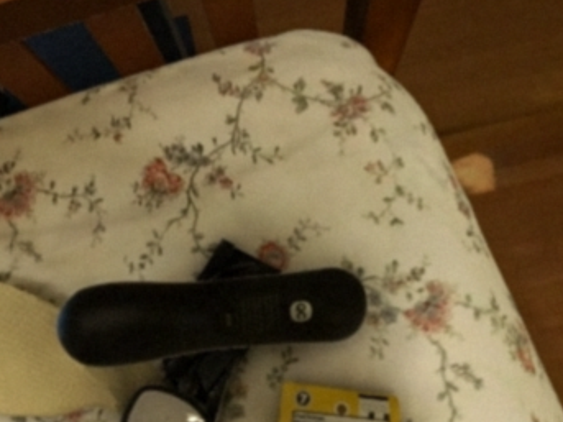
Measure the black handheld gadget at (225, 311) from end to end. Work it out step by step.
Actual span ≈ 18.8 cm
Edge pixels: (55, 331), (367, 296)
Span in the image = √((367 - 55)² + (331 - 296)²) = 314 px
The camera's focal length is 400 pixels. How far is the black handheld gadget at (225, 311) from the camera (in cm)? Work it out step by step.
Depth = focal length · actual span / span in the image = 400 · 18.8 / 314 = 23.9 cm
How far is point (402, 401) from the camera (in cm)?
27.5
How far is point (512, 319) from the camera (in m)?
0.32
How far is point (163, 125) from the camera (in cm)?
32.4
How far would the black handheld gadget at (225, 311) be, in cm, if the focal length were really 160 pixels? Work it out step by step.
Depth = focal length · actual span / span in the image = 160 · 18.8 / 314 = 9.6 cm
